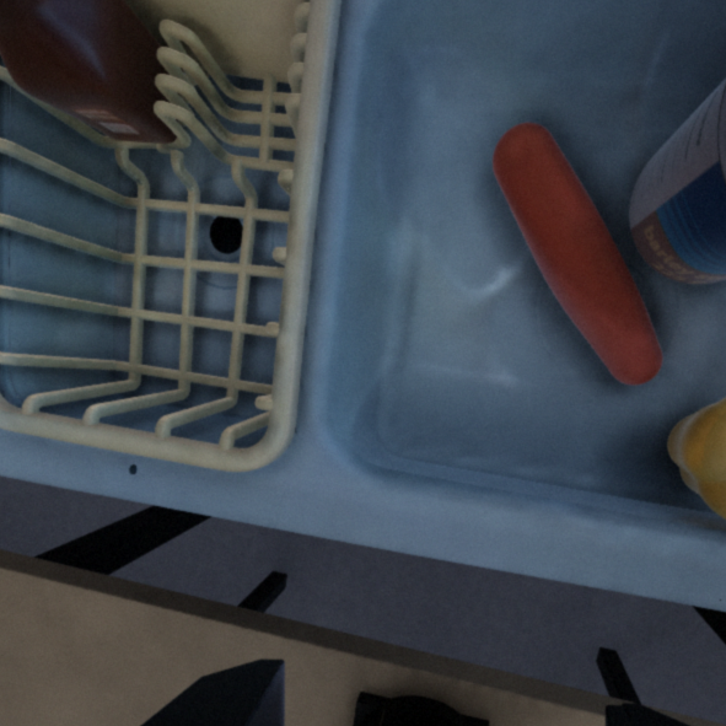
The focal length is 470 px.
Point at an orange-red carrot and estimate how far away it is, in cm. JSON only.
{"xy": [542, 171], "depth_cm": 17.7}
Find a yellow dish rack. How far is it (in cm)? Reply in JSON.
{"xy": [178, 4], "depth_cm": 16.5}
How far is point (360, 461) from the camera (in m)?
0.18
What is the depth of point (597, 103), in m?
0.19
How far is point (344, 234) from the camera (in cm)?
16.7
